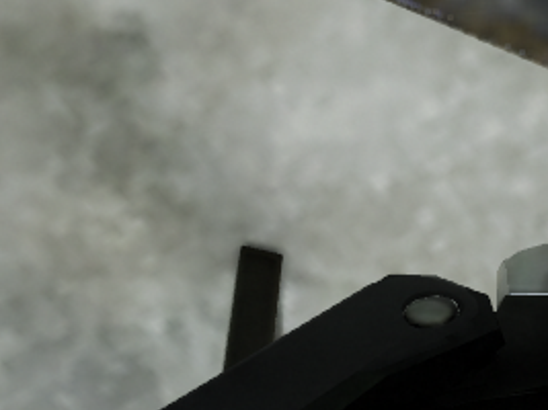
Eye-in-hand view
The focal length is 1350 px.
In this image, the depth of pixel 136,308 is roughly 116.2 centimeters.
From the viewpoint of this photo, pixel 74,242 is 113.5 centimeters away.
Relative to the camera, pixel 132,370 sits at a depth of 119.5 centimeters.
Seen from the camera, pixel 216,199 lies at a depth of 109.9 centimeters.
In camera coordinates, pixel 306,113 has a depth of 105.1 centimeters.
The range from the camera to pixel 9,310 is 117.6 centimeters.
